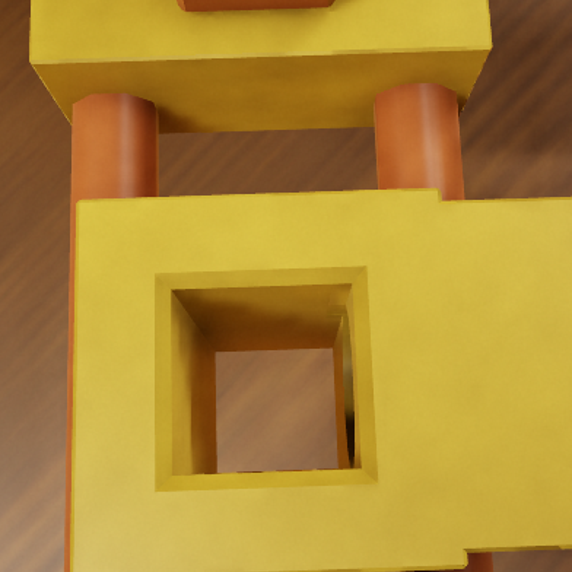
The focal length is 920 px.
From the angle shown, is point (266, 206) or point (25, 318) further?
point (25, 318)

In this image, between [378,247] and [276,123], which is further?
[276,123]

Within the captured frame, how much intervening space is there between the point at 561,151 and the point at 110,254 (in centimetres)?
14.6

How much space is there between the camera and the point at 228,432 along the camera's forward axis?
181 mm

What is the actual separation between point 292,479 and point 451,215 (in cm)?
2.1

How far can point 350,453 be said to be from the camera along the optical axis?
3.06 inches

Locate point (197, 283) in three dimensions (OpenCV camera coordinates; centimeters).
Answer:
(-0.6, 0.0, 6.5)

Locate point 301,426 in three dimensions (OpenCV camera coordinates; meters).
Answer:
(0.003, 0.028, 0.181)

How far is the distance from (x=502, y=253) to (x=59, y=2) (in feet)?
0.165

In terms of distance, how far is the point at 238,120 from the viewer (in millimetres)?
102

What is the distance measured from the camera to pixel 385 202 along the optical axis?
0.213 ft

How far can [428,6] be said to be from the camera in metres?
0.087

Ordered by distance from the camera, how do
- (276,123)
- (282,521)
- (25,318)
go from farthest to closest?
1. (25,318)
2. (276,123)
3. (282,521)

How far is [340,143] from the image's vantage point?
19.1 centimetres

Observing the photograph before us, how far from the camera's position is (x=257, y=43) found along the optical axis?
8.7 centimetres

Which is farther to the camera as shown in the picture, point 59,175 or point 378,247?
point 59,175

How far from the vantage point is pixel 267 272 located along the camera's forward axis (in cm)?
6.4

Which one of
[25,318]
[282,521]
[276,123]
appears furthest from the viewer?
[25,318]

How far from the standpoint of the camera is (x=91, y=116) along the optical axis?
0.094 metres

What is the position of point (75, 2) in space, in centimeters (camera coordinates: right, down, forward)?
(-2.0, -2.7, 8.8)
